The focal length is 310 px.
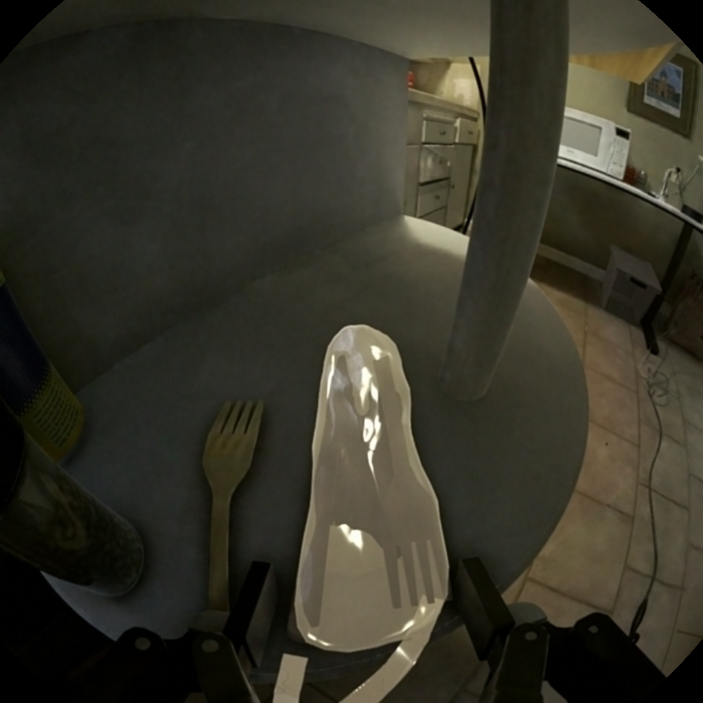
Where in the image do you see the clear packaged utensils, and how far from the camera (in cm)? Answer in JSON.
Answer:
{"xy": [362, 572], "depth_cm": 9.3}

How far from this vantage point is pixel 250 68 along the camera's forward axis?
164 millimetres

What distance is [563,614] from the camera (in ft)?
1.401

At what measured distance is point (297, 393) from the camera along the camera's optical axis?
0.177 metres

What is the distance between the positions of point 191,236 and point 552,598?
93.9 cm

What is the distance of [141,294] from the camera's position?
19.3 cm

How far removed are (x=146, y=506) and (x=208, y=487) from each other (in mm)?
36

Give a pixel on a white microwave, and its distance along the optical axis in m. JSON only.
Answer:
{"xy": [580, 142], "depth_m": 1.032}

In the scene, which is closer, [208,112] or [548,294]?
[208,112]

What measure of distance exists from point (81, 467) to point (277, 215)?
254mm

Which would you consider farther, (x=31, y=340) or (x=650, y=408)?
(x=650, y=408)

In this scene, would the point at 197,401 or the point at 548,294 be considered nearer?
the point at 197,401

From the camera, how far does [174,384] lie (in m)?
0.181

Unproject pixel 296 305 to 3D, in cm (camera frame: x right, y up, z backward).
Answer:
(-4.4, 3.6, -24.5)

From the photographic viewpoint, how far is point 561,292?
4.960 feet

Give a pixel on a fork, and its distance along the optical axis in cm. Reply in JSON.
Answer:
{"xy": [233, 463], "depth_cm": 12.7}

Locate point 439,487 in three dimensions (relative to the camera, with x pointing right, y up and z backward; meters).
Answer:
(0.041, -0.063, -0.133)

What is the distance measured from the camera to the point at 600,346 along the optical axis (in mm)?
1152

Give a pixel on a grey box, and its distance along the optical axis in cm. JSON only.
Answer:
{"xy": [631, 279], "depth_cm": 116.2}

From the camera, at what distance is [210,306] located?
24.8 centimetres

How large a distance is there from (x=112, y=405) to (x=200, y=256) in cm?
13.2
